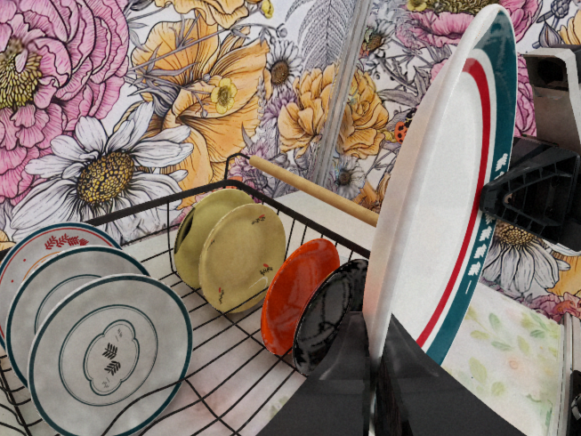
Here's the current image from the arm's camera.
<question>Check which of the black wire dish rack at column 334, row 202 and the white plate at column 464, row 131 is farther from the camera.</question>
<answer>The black wire dish rack is deeper.</answer>
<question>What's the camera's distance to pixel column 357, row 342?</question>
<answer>It's 7.0 cm away.</answer>
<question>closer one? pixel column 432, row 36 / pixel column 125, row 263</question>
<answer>Pretty sure it's pixel column 125, row 263.</answer>
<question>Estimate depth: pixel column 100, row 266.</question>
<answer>Looks like 29.6 cm.</answer>
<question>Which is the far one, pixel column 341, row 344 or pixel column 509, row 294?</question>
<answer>Farther: pixel column 509, row 294</answer>
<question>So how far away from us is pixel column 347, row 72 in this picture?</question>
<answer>It's about 77.9 cm away.</answer>
